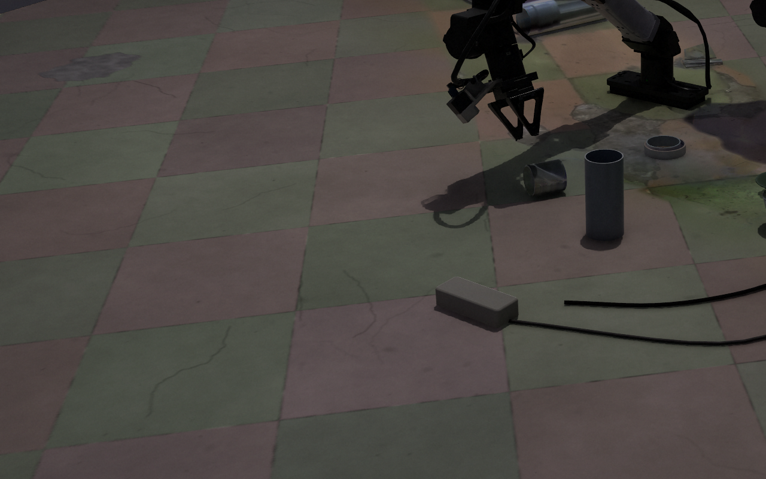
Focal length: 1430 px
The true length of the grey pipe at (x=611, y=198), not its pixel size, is 0.14 metres.
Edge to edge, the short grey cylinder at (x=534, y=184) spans 0.05 metres.
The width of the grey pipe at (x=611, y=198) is 0.06 metres.
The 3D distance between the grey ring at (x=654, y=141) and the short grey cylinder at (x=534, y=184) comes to 0.31 metres.
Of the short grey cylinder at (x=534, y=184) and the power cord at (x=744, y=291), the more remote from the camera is the short grey cylinder.
